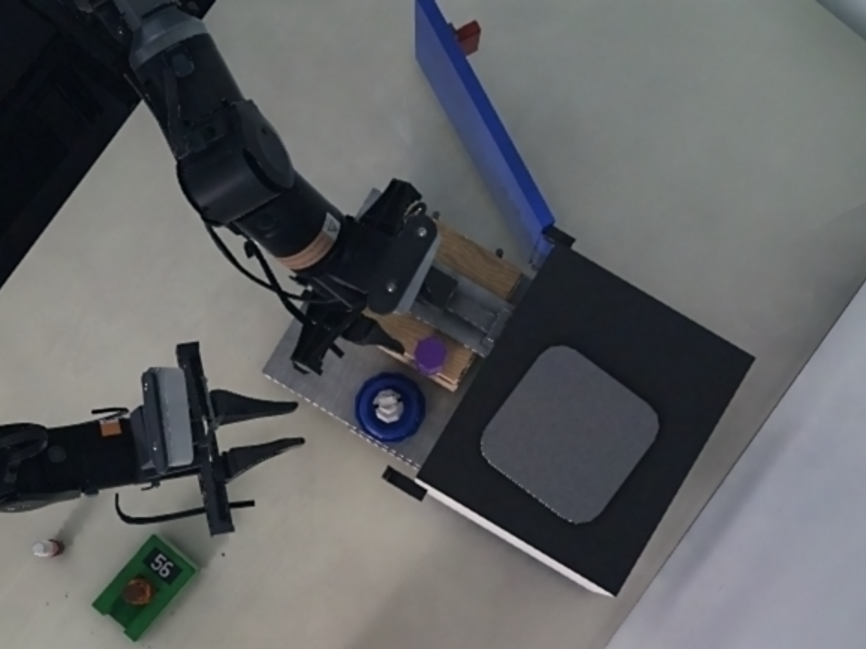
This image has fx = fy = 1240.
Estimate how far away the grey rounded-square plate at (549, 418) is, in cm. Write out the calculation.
Physical span ≈ 12.2 cm
Edge pixels: (527, 491), (612, 377)
Span in pixels = sqrt((612 - 527)^2 + (491 - 377)^2) = 142 px
Distance = focal length * physical span / span in pixels = 1240 * 12.2 / 142 = 106.5 cm
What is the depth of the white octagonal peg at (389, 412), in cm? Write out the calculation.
Physical span ≈ 5.6 cm
Edge pixels: (389, 379), (389, 439)
Span in pixels = 439 - 379 = 60 px
Distance = focal length * physical span / span in pixels = 1240 * 5.6 / 60 = 115.7 cm
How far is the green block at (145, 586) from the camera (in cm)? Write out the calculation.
Physical span ≈ 5.9 cm
Edge pixels: (123, 567), (169, 607)
Span in pixels = sqrt((169 - 123)^2 + (607 - 567)^2) = 61 px
Distance = focal length * physical span / span in pixels = 1240 * 5.9 / 61 = 119.9 cm
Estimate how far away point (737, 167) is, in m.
1.255
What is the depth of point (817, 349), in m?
1.242
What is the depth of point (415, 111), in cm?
125.5
